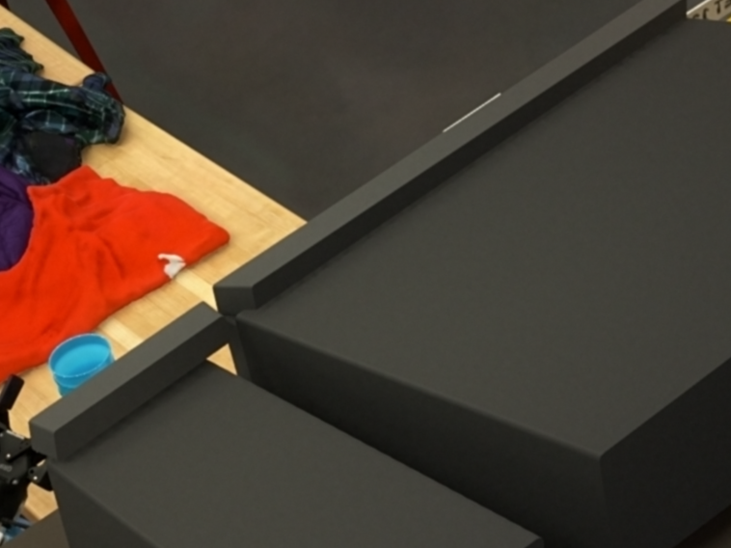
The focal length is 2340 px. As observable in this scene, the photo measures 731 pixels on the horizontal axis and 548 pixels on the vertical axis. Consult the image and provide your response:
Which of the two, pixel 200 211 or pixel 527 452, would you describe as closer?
pixel 527 452

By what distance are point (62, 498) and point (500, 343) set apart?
31.6 cm

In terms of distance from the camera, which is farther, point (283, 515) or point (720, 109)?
point (720, 109)

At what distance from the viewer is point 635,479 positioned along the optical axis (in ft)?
4.461

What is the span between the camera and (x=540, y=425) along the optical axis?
1.372 meters

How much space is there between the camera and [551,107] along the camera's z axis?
1.673m

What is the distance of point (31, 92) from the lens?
3.624 m

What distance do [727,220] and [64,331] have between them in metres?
1.871

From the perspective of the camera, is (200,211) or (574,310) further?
(200,211)

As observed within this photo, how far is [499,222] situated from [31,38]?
247.7 cm

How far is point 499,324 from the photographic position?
147.3 centimetres

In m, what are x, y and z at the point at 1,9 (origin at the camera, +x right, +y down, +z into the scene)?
(-0.629, -0.457, 4.034)

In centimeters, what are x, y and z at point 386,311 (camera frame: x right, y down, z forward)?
(1.4, 2.4, 152.9)

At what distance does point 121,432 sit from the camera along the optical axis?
1543mm

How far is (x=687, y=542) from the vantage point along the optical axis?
148.0 cm

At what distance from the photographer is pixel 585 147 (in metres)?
1.614

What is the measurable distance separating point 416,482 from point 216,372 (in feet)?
0.730
